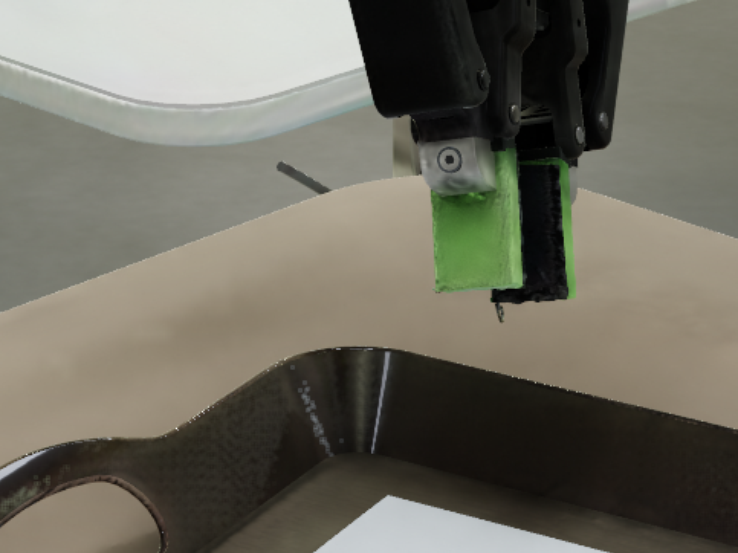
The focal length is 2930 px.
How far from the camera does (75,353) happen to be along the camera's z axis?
36.50 inches

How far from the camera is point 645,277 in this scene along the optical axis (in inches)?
38.75

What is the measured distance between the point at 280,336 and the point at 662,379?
4.88 inches

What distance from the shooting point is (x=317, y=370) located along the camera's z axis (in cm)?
85.4

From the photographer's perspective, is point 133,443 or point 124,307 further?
point 124,307

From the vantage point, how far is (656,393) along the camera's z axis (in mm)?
899

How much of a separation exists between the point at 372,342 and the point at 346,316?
0.02 meters

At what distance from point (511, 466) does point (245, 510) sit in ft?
0.25

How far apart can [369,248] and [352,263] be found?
0.01 m

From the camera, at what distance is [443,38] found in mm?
727

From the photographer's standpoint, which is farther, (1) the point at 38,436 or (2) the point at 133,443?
(1) the point at 38,436

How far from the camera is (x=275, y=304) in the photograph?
96.3cm

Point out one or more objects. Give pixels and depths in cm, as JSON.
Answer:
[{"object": "brown tray", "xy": [550, 457], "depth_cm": 82.7}]

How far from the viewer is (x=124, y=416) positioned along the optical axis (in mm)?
885

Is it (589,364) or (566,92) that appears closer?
(566,92)

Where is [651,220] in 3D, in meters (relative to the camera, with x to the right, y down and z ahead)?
(0.100, -0.020, 1.032)

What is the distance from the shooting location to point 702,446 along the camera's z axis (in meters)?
0.81

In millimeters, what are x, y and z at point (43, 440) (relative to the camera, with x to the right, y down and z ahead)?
(-96, 49, 869)
